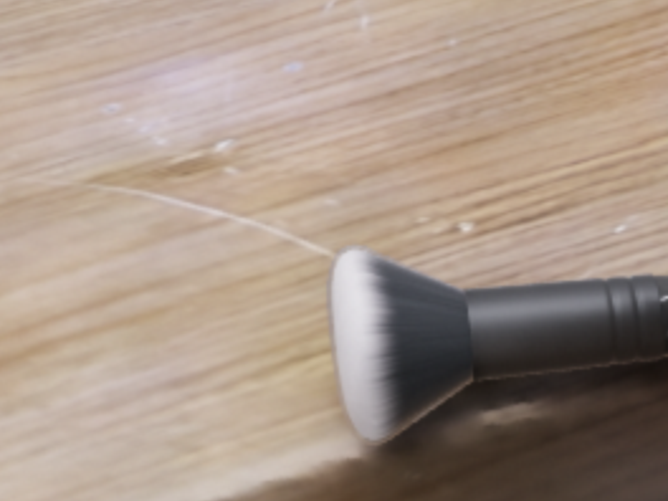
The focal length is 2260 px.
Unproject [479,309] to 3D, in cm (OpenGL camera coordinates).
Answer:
(2.7, -1.1, -42.2)

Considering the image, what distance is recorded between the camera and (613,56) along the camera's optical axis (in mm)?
548

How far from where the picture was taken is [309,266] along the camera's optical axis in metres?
0.483

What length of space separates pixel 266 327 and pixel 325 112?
92 mm

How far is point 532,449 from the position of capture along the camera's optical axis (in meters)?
0.417

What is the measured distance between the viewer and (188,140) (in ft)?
1.769

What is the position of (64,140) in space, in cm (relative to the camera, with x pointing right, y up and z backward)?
(-6.4, 2.6, -54.8)

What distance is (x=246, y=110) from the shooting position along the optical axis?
1.801 ft

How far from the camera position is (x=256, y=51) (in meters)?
0.575

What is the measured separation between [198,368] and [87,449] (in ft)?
0.101

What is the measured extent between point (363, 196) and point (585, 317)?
0.097 meters

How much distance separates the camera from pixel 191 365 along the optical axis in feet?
1.499

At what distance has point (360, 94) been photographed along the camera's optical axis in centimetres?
54.8
